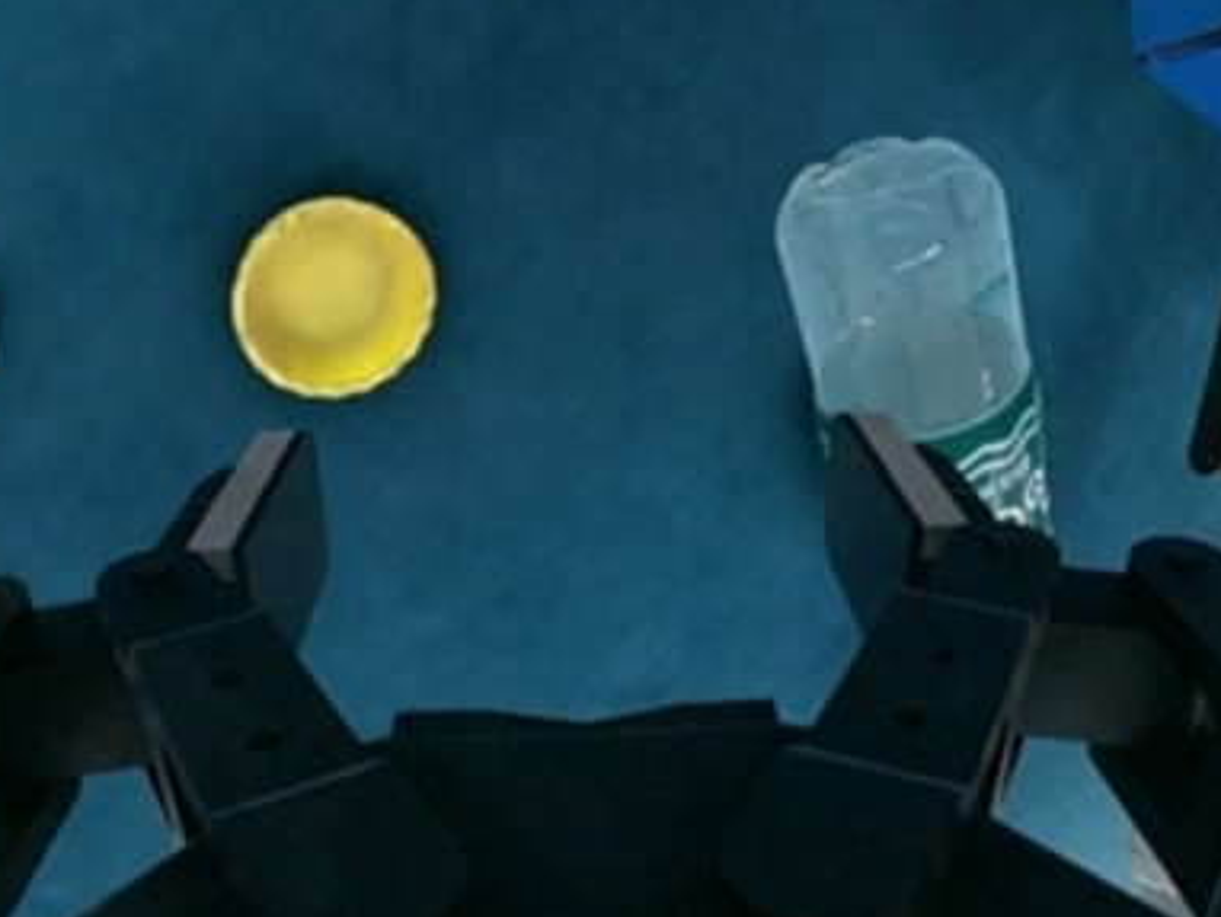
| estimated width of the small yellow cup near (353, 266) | 5 centimeters |
